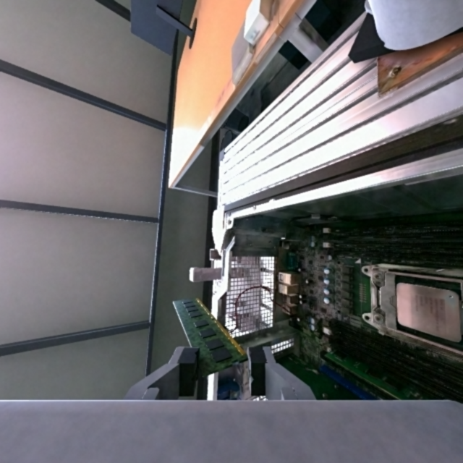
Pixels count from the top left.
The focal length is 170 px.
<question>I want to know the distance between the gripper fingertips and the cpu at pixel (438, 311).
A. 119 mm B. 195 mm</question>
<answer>B</answer>
